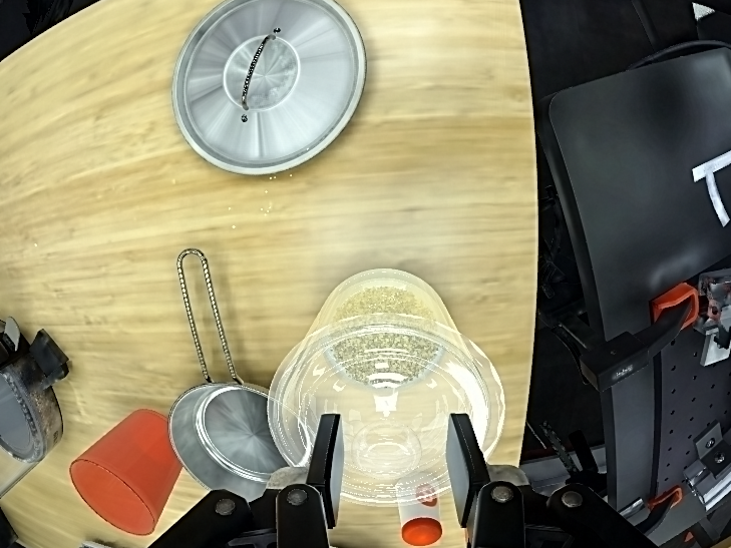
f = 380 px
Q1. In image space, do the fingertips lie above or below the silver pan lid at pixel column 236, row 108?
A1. below

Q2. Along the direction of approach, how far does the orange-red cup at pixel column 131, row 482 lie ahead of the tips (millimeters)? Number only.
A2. 28

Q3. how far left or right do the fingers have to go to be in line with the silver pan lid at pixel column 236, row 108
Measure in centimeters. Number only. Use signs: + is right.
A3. -8.9

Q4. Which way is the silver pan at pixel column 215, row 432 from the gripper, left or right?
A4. left

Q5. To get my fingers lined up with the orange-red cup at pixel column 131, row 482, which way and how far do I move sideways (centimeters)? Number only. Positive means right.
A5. -16.7

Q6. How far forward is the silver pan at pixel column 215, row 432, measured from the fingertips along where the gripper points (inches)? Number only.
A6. 4.1

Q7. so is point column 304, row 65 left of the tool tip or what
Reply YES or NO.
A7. YES

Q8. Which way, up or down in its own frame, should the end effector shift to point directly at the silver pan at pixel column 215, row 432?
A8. down

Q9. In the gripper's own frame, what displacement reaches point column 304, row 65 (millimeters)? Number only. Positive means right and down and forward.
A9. (-49, -155, 98)

